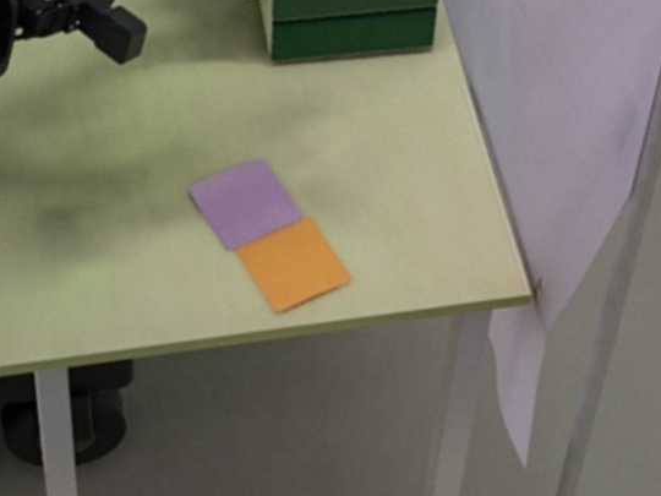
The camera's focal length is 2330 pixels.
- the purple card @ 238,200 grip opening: 0.10 m.
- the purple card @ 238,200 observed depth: 2.65 m.
